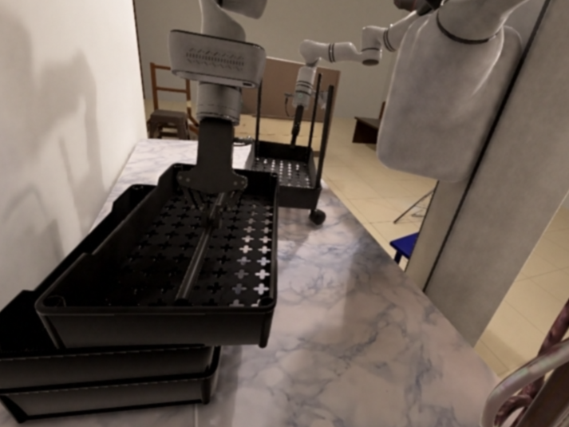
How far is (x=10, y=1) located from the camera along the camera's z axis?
406mm

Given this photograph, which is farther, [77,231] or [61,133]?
[77,231]

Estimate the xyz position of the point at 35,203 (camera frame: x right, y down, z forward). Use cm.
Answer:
(-35.0, -2.1, 46.9)

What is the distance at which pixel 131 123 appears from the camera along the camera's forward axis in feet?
3.540

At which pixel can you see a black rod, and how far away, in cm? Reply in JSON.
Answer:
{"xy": [200, 249], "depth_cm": 35.2}

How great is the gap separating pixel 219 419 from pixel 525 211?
1.849 ft

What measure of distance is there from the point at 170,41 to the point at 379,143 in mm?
364

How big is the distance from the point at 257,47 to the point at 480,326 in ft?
2.290

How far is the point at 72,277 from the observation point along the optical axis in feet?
1.014

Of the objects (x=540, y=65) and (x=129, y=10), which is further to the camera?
(x=129, y=10)

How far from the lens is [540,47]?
31.9cm

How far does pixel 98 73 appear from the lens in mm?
739

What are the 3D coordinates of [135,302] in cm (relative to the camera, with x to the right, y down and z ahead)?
(-15.5, 9.4, 34.3)

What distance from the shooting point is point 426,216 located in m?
0.692

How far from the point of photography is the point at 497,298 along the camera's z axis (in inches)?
20.63

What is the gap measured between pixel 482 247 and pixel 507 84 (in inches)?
11.75

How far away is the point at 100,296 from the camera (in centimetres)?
34.9

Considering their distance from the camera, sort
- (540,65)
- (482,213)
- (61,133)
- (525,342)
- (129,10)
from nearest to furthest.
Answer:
(540,65) < (482,213) < (61,133) < (129,10) < (525,342)
